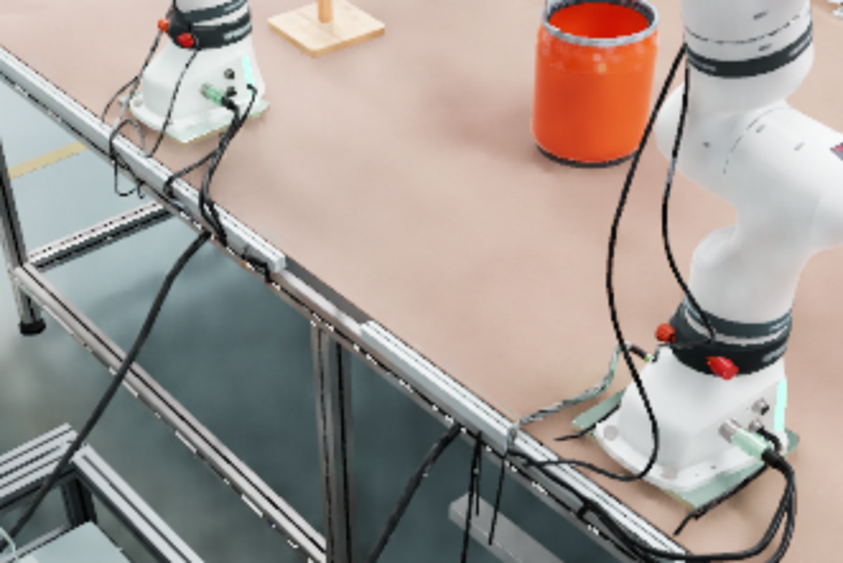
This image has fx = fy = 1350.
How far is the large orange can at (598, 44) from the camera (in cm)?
191.2
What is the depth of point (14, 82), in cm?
243.9
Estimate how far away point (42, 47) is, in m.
2.424
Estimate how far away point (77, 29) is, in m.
2.473
